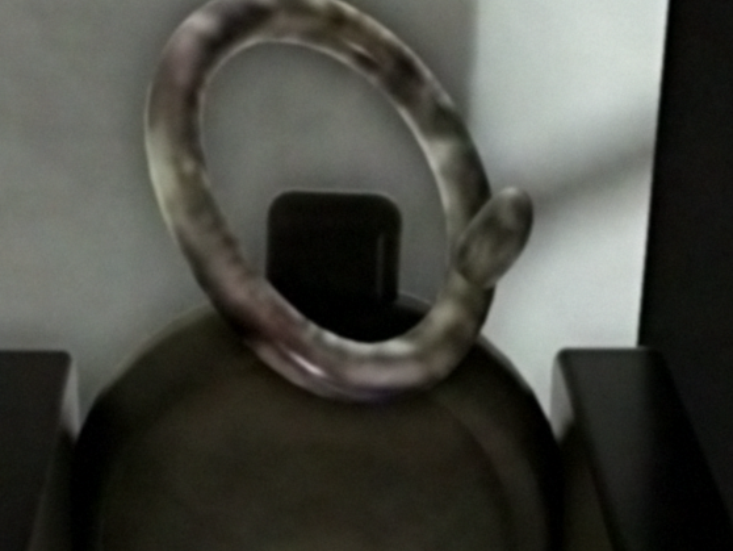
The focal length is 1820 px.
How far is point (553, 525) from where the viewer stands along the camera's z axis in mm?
118

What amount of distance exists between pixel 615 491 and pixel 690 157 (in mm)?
61

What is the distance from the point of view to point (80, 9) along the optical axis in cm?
13.4

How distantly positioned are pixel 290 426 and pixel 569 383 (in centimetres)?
1.8

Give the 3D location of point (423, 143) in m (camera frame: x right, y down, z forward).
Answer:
(0.004, -0.008, 0.113)

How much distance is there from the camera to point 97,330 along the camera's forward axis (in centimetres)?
14.5

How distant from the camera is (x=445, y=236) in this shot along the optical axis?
5.62 inches

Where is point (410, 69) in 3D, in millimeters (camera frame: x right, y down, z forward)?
(3, -13, 112)

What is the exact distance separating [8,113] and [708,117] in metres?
0.06

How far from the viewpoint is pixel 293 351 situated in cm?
9.7

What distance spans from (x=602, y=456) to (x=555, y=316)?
0.04 m

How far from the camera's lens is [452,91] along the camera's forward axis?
13.8 centimetres

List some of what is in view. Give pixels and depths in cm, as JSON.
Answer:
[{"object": "round disc", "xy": [399, 509], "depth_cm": 11.6}]

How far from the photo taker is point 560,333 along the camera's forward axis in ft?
0.48

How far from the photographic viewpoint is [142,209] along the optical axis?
14.1cm
